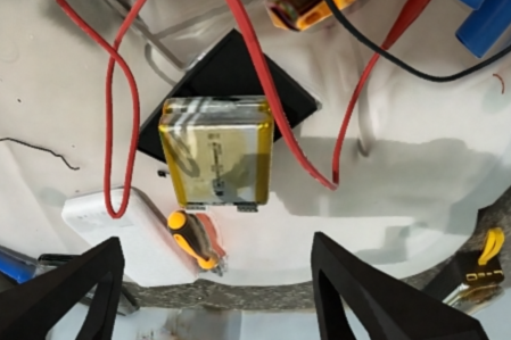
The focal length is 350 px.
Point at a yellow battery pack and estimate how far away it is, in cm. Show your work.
Pixel: (214, 140)
Edge pixels: (165, 154), (272, 154)
Span in the image = 272 - 165 = 107 px
Real span ≈ 5.2 cm
Distance from the camera = focal length * real span / span in the image = 350 * 5.2 / 107 = 17.0 cm
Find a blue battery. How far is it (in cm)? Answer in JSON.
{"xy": [485, 18], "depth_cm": 12.1}
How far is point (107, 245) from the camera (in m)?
0.117
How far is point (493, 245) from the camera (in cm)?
29.1
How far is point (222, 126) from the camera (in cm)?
15.6
